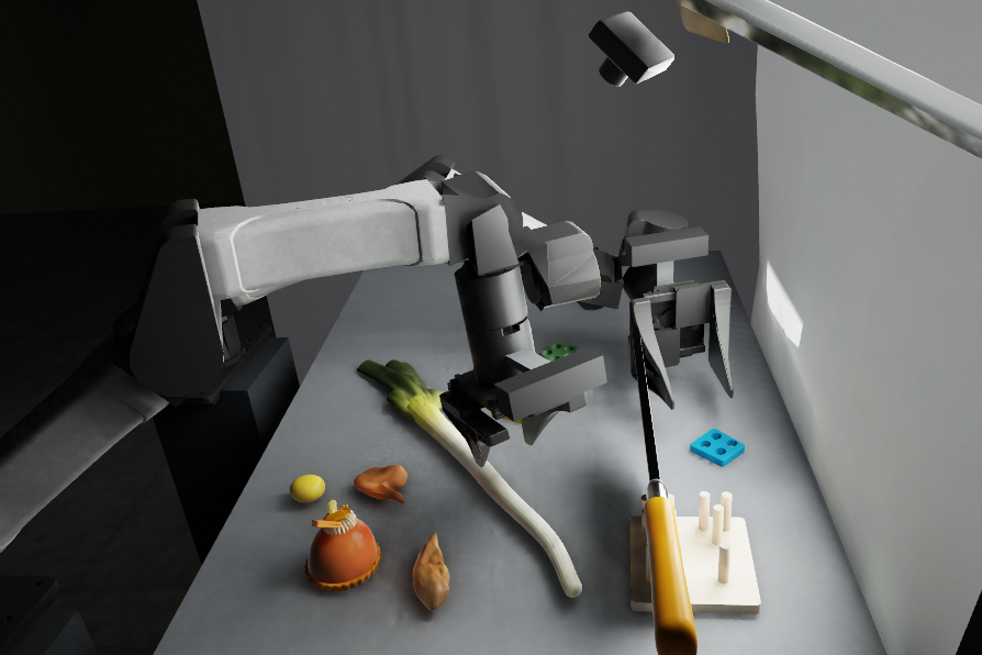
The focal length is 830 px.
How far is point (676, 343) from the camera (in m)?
0.956
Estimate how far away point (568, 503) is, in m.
0.824
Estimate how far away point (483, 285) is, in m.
0.696
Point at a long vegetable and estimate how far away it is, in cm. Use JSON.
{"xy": [424, 399], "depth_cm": 95.9}
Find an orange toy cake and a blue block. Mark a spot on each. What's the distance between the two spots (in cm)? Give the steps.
Orange toy cake: pixel (334, 563), depth ≈ 72.9 cm
Blue block: pixel (732, 450), depth ≈ 87.2 cm
Difference across the image ≈ 38.6 cm
Depth difference = 87.2 - 72.9 = 14.3 cm
Total distance = sqrt(difference across the image^2 + depth difference^2) = sqrt(38.6^2 + 14.3^2) = 41.2 cm
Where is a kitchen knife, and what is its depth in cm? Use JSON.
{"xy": [666, 617], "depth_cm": 50.6}
